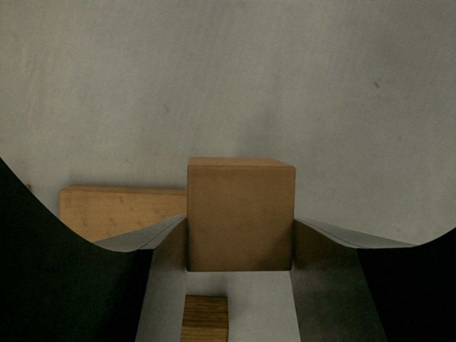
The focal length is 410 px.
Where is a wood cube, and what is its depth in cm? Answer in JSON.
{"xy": [247, 216], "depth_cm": 11.3}
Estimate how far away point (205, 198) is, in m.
0.111
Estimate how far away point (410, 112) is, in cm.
19.1
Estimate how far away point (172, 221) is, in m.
0.103
